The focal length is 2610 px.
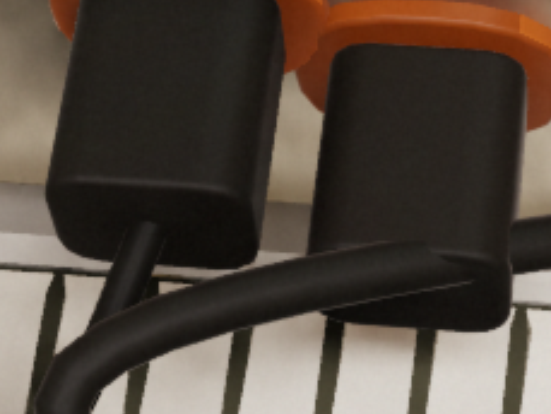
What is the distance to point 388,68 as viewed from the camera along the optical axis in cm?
30.9

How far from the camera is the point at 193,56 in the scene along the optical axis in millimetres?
298

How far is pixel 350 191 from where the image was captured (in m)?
0.301

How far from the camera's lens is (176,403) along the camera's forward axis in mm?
346

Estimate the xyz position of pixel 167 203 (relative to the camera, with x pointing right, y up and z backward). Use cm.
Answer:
(-1.2, 0.0, -29.3)

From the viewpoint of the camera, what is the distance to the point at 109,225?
29.9 cm

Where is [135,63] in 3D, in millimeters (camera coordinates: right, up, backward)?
(-16, 16, -298)

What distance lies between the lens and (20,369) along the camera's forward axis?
34.9 centimetres

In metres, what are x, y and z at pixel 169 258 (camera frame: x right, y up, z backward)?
(-0.012, -0.006, -0.305)

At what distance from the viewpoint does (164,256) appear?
30.5 centimetres

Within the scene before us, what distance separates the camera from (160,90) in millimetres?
296

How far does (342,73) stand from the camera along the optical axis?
0.310 meters
